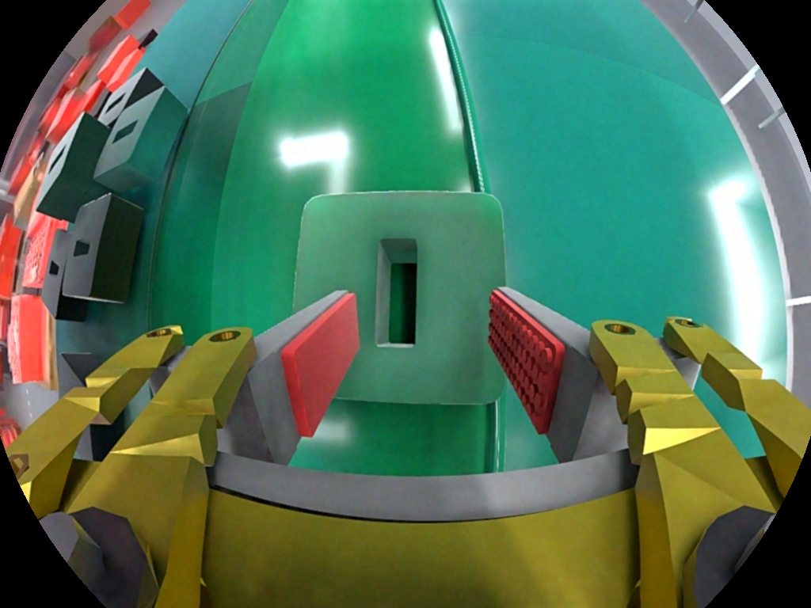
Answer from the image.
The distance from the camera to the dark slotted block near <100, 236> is 16.4 cm.
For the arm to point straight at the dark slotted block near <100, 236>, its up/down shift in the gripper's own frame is 5.4 cm up.
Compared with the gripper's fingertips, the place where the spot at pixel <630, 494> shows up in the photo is lower.
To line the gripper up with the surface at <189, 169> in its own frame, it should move 23.0 cm left and 11.1 cm up.
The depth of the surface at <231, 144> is 21.5 cm.
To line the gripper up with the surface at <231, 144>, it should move 17.8 cm left and 12.6 cm up.
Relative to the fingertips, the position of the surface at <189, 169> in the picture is higher.
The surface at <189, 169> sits 28.5 cm from the gripper's fingertips.
